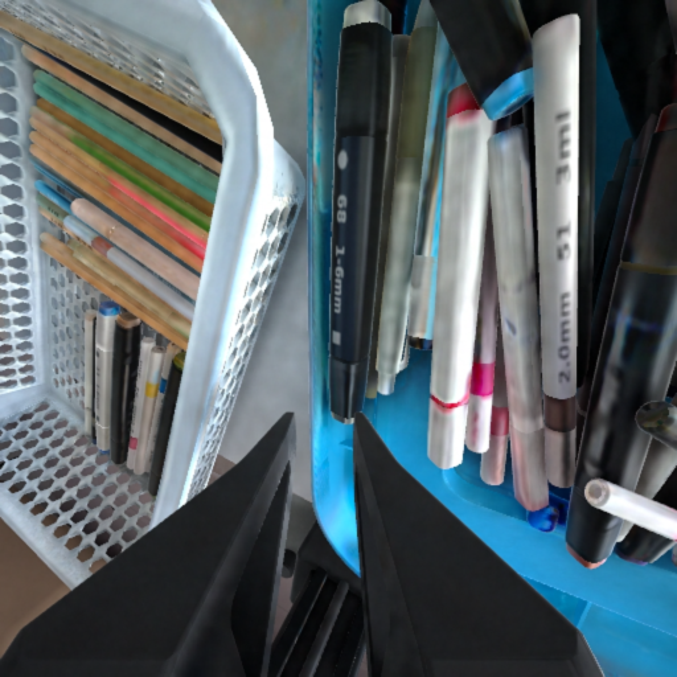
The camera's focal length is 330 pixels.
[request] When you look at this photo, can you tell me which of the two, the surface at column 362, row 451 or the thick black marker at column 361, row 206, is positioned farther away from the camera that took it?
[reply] the thick black marker at column 361, row 206
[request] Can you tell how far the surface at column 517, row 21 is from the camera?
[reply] about 7.9 centimeters
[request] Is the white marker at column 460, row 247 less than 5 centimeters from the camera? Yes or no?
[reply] no
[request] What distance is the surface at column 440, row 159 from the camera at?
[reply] about 10.7 centimeters
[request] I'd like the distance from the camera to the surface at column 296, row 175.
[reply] about 13.8 centimeters
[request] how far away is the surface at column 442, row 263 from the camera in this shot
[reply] about 11.2 centimeters
